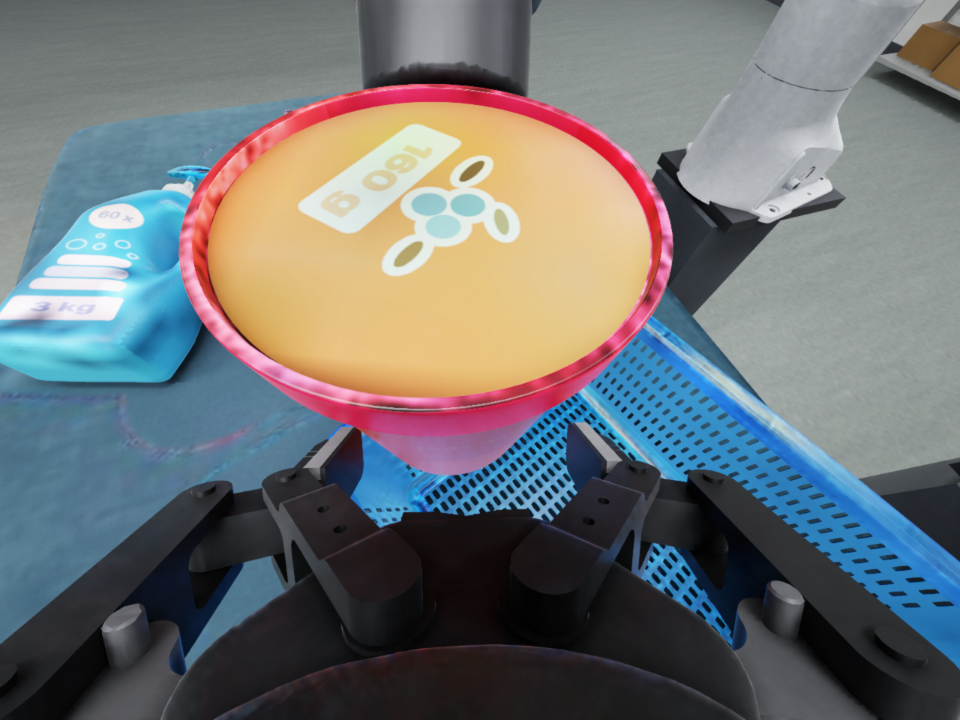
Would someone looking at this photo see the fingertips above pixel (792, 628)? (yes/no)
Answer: Yes
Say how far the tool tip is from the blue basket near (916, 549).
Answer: About 26.8cm
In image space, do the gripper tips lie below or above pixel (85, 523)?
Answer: Above
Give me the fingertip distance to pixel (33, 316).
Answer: About 38.3cm
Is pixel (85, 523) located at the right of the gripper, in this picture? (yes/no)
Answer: No
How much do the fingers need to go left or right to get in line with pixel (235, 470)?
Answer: Left 19.8cm
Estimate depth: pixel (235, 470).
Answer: About 30.3cm
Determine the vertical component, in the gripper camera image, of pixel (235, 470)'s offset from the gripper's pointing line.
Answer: Down 8.7cm
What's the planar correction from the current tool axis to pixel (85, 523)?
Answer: Left 30.2cm; down 11.7cm
